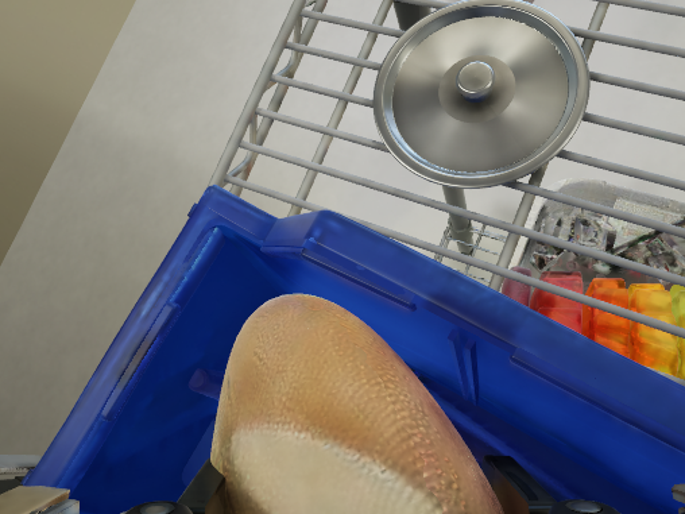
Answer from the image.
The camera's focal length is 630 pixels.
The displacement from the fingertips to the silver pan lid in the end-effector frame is 7.1 centimetres right, 14.2 centimetres up and 13.4 centimetres forward.
